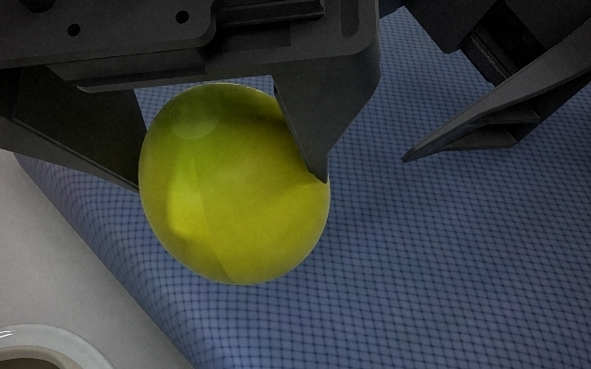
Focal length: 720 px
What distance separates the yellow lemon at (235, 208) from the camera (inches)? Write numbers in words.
seven inches

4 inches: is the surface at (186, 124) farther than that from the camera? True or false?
true

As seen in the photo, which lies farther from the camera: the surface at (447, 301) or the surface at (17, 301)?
the surface at (17, 301)

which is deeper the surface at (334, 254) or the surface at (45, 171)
the surface at (45, 171)

